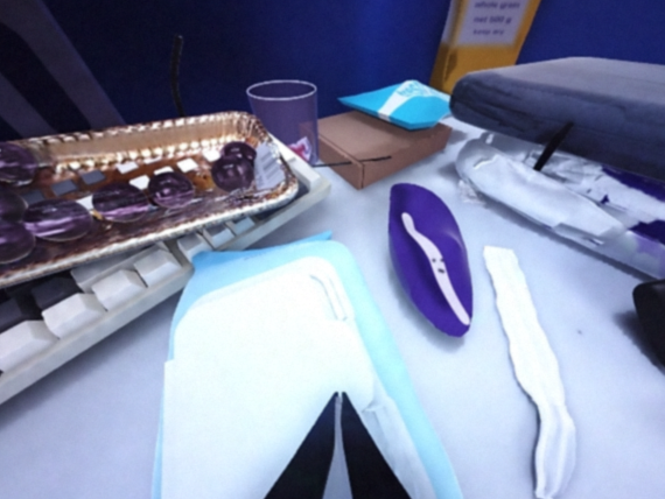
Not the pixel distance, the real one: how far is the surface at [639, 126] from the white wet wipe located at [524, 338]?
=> It comes to 0.19 m.
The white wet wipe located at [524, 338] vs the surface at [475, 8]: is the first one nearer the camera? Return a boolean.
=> True
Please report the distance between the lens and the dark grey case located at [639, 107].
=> About 0.15 m from the camera.
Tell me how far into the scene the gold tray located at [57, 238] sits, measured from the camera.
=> Maybe 0.13 m.
